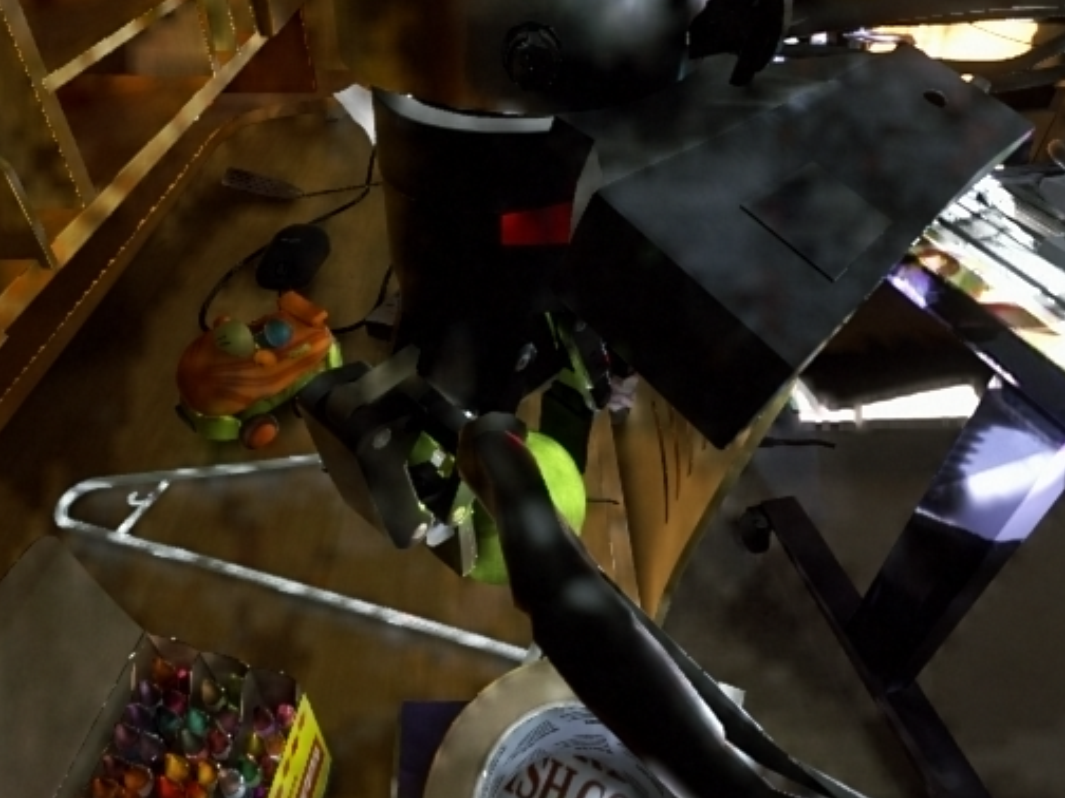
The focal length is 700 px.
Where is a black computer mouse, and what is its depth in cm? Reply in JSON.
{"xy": [290, 248], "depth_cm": 68.8}
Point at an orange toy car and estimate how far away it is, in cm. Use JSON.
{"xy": [212, 370], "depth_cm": 49.9}
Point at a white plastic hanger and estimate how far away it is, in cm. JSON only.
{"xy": [60, 514], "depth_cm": 46.0}
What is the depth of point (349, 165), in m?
0.90
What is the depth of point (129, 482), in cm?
48.5
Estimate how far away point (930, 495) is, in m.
0.86
